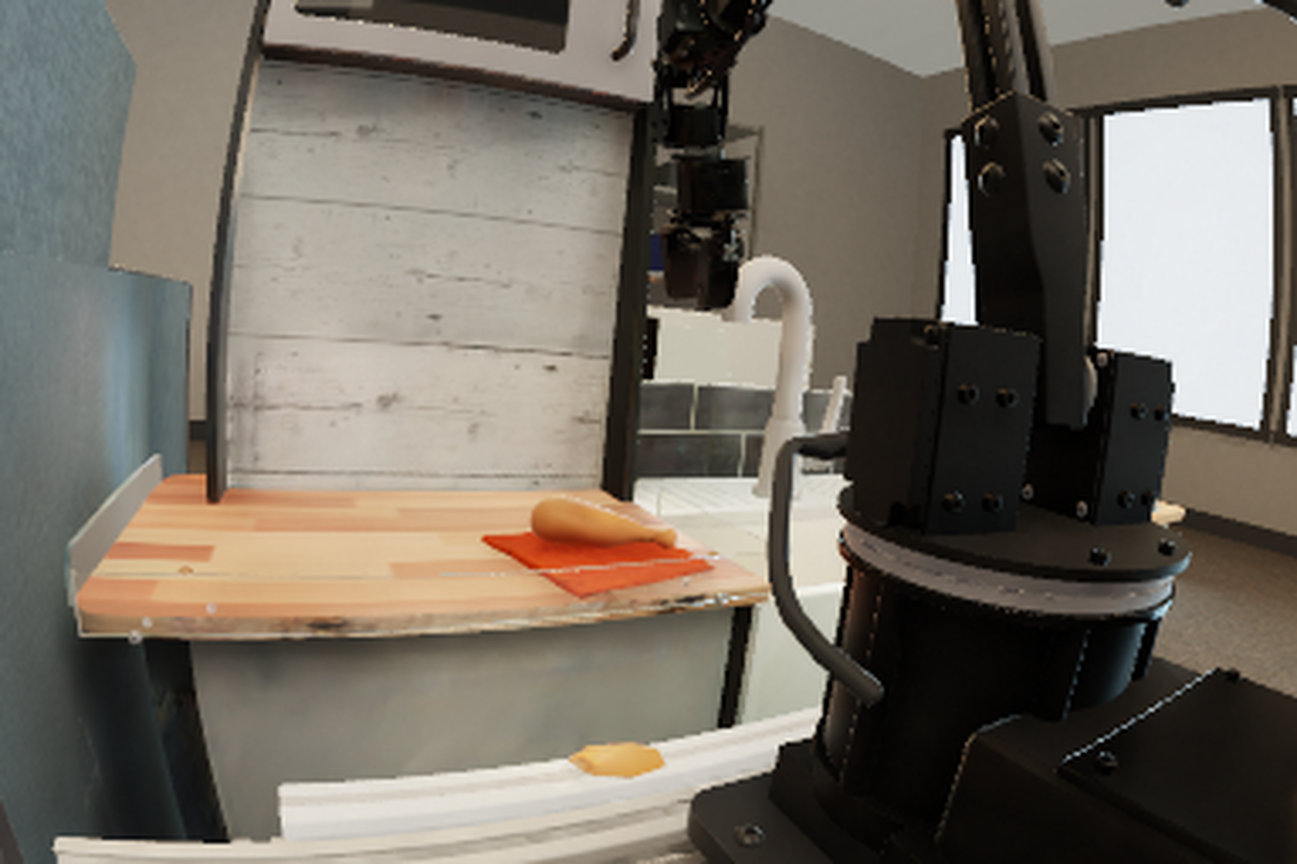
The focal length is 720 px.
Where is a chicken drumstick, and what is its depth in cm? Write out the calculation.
Location: (560, 526)
Opposite edges: (531, 517), (676, 532)
Apparent span = sqrt((676 - 531)^2 + (532 - 517)^2) = 146 px
Actual span ≈ 9.0 cm
Depth = focal length * actual span / apparent span = 720 * 9.0 / 146 = 44.4 cm
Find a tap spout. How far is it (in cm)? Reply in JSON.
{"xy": [794, 296], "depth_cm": 64.8}
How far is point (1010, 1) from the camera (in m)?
0.164
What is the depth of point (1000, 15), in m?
0.163
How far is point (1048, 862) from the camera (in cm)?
10.4
